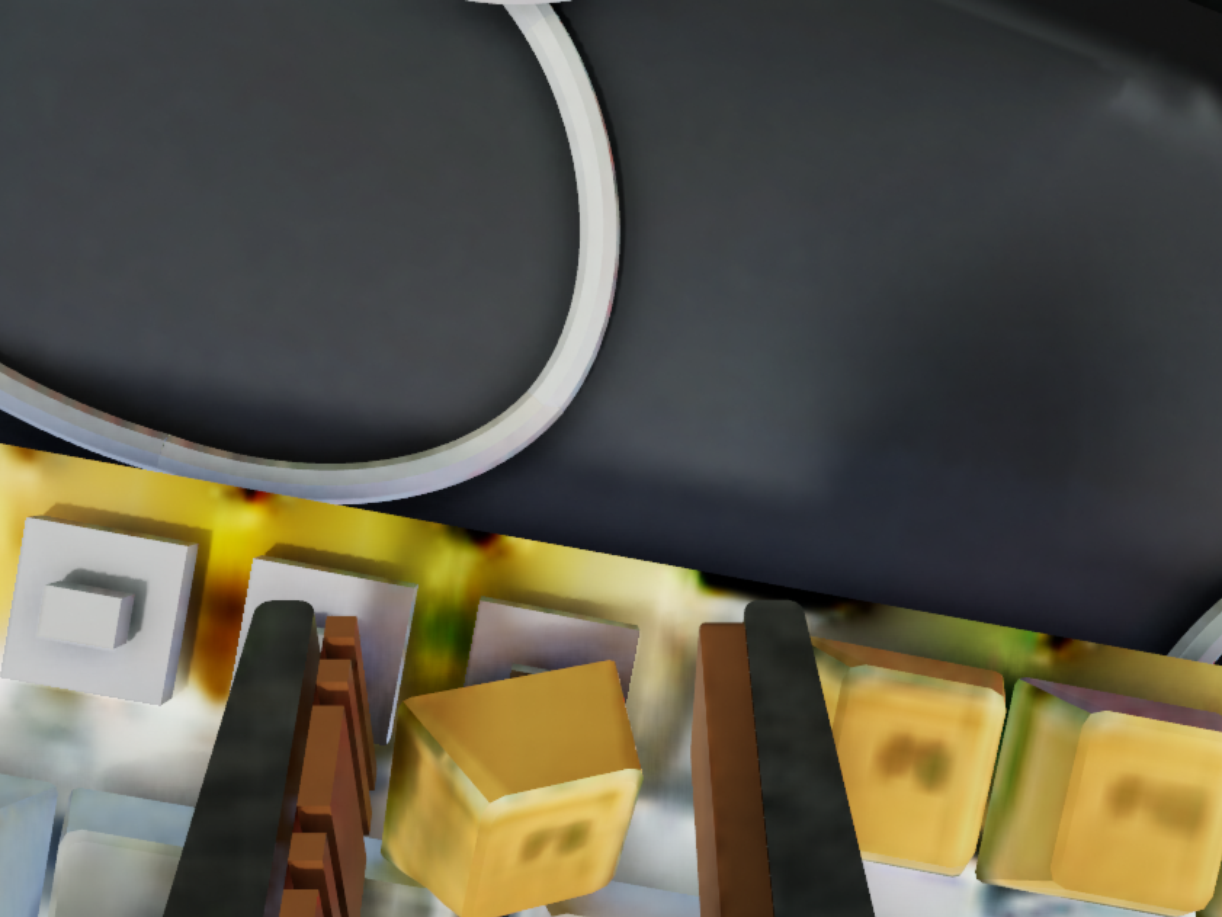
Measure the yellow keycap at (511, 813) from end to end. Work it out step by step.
True span ≈ 1.7 cm
Edge pixels: (487, 683), (529, 908)
Apparent span = √((529 - 487)² + (908 - 683)²) = 229 px
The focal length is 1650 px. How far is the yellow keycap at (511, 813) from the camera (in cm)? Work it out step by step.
Distance = focal length · true span / apparent span = 1650 · 1.7 / 229 = 12.2 cm
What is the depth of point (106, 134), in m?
0.156
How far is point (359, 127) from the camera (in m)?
0.157
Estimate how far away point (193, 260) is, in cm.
15.6
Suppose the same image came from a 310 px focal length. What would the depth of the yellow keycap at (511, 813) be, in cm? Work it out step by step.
Distance = focal length · true span / apparent span = 310 · 1.7 / 229 = 2.3 cm
